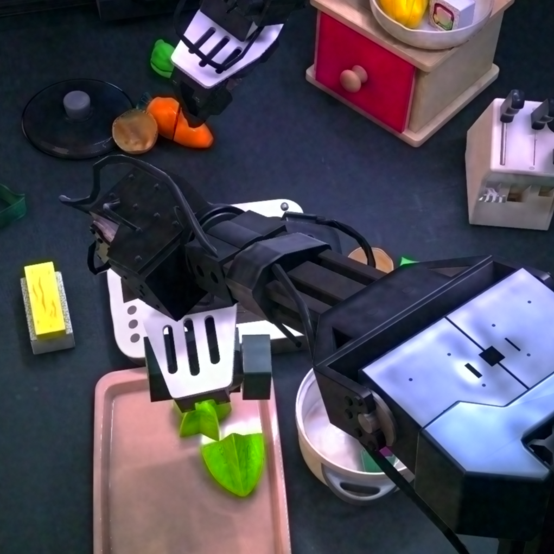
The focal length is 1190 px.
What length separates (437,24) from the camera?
44.13 inches

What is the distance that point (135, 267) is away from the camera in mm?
634

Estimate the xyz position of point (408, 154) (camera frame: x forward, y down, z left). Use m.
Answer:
(1.182, -0.122, -0.131)

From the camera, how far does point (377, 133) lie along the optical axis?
119.9 centimetres

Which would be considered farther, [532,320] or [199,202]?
[199,202]

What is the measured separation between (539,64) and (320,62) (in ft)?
0.81

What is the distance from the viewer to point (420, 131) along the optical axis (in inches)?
46.77

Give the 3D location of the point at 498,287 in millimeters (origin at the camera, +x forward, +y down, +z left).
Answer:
(489, 4, -91)

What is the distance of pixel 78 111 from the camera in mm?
1167

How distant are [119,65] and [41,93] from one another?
9.1cm

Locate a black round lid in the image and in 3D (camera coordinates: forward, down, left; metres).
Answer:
[82, 104], at (1.167, -0.170, 0.191)

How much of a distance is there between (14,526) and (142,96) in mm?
454

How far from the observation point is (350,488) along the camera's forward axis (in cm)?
90.7

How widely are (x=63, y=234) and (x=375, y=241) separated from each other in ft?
0.96

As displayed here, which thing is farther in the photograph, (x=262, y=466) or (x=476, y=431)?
(x=262, y=466)

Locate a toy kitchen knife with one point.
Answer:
(540,113)

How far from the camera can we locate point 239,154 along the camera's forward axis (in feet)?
3.85

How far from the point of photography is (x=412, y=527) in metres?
0.94

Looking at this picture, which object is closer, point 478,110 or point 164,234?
point 164,234
